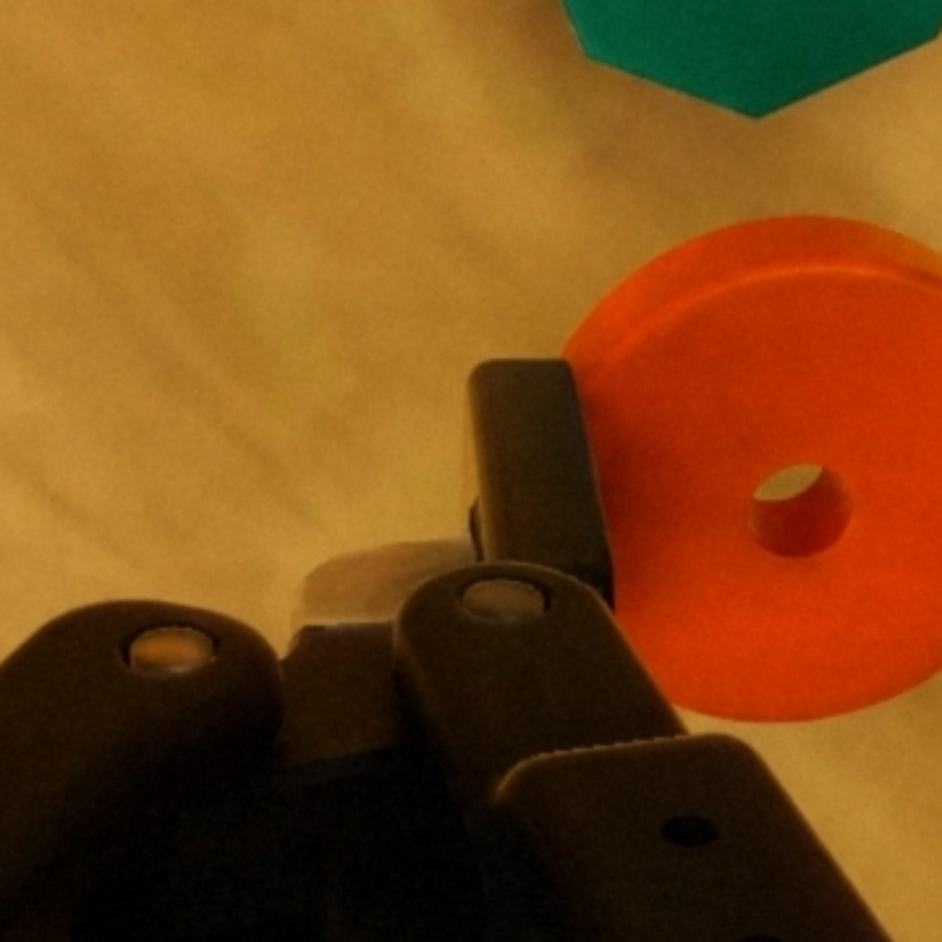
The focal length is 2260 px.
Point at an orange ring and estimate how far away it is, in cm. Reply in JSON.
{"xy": [846, 553], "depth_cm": 16.2}
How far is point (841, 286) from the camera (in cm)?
15.2
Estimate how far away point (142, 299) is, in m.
0.24
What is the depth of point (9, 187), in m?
0.23
